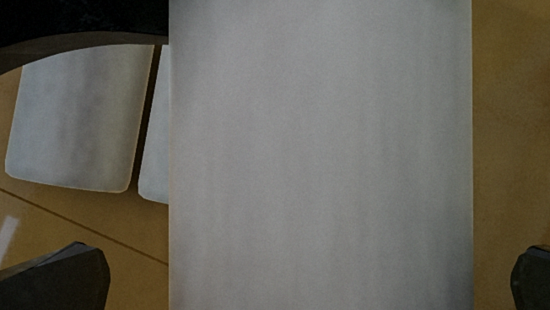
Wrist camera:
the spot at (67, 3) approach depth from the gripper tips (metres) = 0.064
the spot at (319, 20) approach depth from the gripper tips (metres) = 0.007
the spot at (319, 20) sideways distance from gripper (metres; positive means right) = +0.001
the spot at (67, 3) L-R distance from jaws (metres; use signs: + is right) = -0.062
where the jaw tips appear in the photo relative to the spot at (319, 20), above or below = below
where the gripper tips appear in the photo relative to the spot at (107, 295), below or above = above
